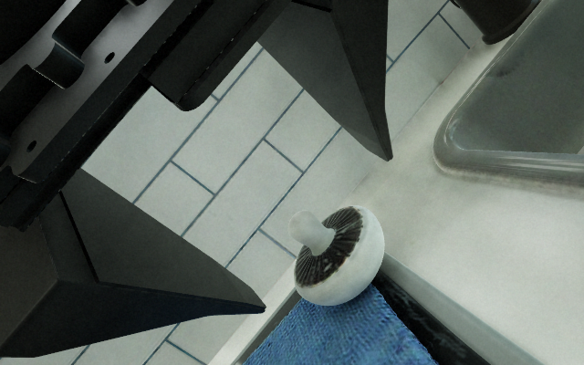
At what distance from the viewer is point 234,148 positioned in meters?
0.23

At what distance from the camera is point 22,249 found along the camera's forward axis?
0.265ft

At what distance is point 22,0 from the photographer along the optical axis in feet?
0.20

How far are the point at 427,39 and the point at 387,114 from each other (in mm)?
60

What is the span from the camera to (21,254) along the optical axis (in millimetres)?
80

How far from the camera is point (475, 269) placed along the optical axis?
11.9cm

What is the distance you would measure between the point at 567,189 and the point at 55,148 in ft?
0.45

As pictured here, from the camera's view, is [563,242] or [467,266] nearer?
[563,242]

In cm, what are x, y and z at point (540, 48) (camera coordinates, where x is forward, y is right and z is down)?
(19.6, 14.1, -7.6)

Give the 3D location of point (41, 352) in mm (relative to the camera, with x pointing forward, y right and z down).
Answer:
(76, -55, 37)

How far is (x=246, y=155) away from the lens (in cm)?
23.2

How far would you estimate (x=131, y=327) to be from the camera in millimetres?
90

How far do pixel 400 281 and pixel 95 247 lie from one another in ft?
0.35

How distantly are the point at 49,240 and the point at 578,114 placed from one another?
26.1 cm

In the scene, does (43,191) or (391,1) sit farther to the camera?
(391,1)

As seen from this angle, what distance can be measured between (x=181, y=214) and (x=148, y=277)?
142 mm

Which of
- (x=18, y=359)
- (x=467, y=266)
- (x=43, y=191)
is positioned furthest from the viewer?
(x=18, y=359)

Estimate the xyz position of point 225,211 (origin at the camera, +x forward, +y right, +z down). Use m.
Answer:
(0.234, -0.045, 0.019)

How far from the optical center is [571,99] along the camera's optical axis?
0.20 metres

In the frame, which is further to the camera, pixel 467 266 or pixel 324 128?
pixel 324 128

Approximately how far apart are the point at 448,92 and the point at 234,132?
0.481 feet

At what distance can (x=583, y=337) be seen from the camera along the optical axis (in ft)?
0.27

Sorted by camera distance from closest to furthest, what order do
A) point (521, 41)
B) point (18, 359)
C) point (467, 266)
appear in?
point (467, 266) → point (521, 41) → point (18, 359)
